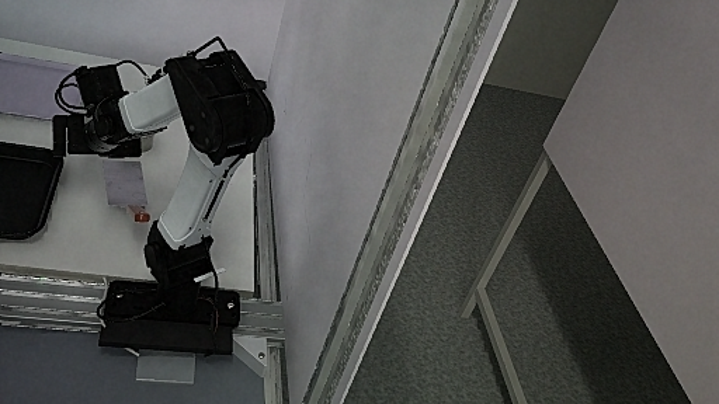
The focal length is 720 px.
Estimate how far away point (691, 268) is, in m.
1.441
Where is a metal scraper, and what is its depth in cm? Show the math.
Position in the image: (131, 198)
Opposite edges: (106, 194), (144, 188)
Size in pixels = √((144 - 106)² + (194 - 188)²) = 38 px
Physical size ≈ 6.9 cm
Distance from the camera = focal length · physical size / size in pixels = 720 · 6.9 / 38 = 130.7 cm
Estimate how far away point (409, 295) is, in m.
2.465
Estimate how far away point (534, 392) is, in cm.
227.5
